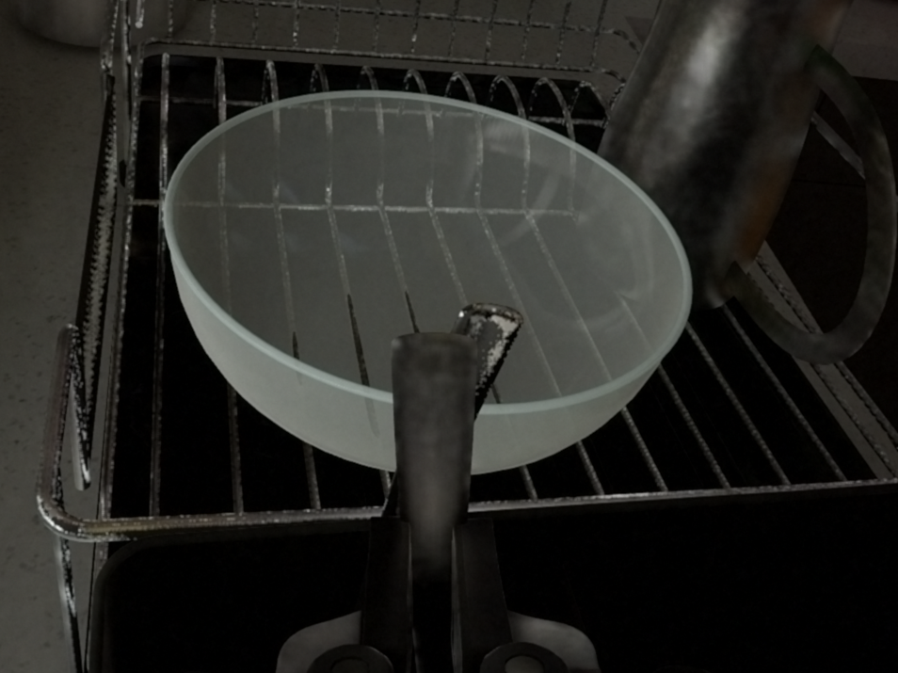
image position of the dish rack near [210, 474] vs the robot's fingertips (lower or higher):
Higher.
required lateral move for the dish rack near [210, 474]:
Left.
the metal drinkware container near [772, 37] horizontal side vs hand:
Right.
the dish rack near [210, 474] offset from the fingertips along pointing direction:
6.7 in.
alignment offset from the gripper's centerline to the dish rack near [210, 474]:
3.1 in to the left / 2.9 in down.
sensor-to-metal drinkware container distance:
13.7 in.
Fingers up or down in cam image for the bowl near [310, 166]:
Up.
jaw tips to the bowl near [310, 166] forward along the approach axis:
9.8 in.
